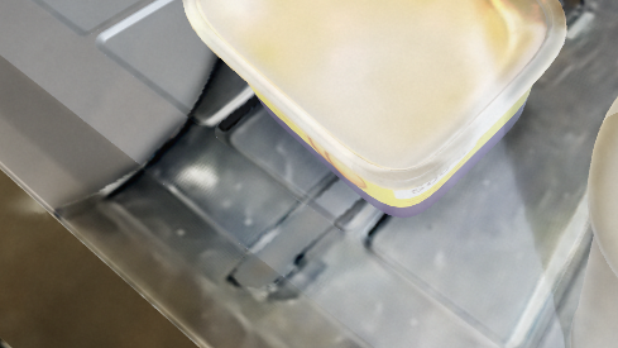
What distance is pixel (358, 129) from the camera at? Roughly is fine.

42 centimeters

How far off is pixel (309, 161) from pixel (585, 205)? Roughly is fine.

11 centimeters

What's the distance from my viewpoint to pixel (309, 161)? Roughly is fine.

51 centimeters

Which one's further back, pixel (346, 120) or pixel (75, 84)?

Pixel (75, 84)

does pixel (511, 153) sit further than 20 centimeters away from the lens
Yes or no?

Yes

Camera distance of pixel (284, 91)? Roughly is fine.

43 centimeters

